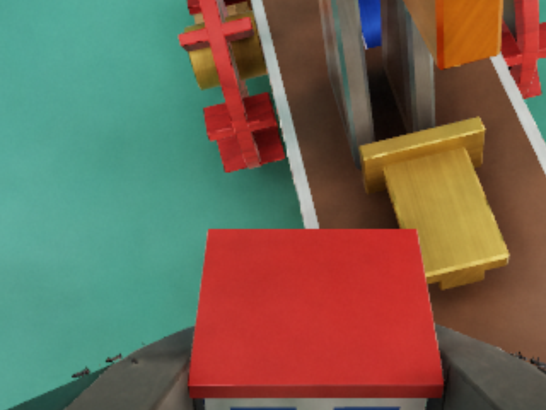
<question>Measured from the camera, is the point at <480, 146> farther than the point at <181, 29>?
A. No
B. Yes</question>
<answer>A</answer>
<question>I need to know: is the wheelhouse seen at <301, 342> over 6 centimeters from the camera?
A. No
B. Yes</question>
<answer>B</answer>
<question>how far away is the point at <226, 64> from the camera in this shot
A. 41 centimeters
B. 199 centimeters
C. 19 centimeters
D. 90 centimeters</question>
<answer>C</answer>
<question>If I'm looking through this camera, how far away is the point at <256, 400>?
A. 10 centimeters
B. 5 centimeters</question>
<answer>A</answer>
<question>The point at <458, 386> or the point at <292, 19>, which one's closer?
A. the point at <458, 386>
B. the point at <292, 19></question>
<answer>A</answer>
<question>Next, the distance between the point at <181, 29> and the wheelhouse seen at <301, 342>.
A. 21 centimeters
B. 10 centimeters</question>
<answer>A</answer>
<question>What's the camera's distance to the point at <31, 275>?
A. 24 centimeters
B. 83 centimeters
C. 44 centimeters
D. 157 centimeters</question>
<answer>A</answer>
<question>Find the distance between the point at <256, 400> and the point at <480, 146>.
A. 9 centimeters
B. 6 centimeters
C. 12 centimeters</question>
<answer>A</answer>
